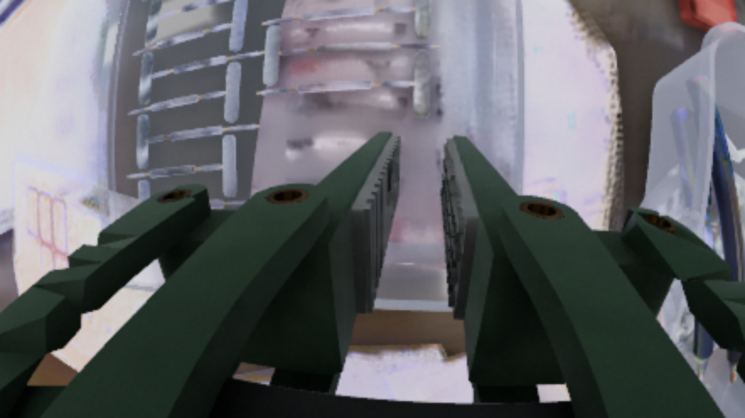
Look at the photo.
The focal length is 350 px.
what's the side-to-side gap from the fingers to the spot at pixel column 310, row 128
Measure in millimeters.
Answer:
51 mm left
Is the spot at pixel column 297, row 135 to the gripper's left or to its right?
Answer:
left
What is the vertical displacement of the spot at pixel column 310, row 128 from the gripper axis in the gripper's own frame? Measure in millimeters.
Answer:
9 mm up
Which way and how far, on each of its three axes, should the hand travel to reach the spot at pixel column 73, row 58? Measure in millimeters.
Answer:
243 mm left / 83 mm up / 59 mm forward
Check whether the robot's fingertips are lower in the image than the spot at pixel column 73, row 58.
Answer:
yes
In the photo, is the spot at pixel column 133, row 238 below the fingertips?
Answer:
yes
